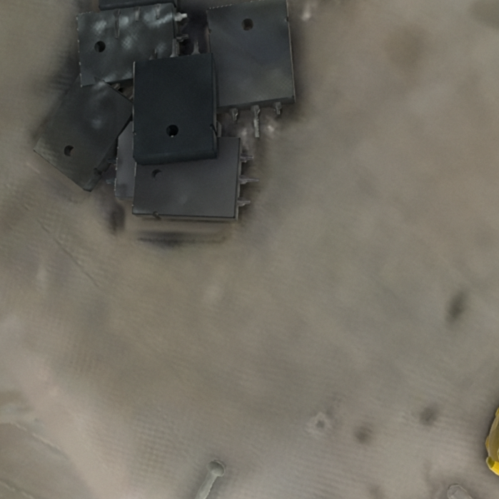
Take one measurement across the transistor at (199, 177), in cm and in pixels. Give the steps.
Actual size ≈ 3.1 cm
Edge pixels: (134, 175), (259, 180)
Apparent size = √((259 − 134)² + (180 − 175)²) = 125 px
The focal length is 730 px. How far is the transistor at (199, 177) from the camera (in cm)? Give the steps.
Distance = focal length × actual size ÷ apparent size = 730 × 3.1 ÷ 125 = 18.1 cm
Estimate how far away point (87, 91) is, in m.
0.191
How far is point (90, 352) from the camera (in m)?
0.192
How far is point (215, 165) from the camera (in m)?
0.177
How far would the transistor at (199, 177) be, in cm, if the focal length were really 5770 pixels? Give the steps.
Distance = focal length × actual size ÷ apparent size = 5770 × 3.1 ÷ 125 = 143.1 cm
